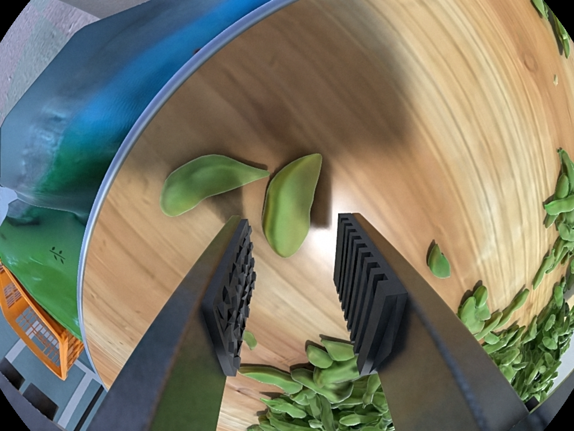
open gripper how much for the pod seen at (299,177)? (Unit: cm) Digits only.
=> 1.7
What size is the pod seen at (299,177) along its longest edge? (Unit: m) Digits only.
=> 0.037
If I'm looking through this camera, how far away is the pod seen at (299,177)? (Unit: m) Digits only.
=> 0.077
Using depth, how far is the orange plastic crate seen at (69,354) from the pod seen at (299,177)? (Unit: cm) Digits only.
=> 76.6
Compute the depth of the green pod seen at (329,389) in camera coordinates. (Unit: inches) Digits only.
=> 4.4
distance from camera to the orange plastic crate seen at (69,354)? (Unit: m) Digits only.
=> 0.345
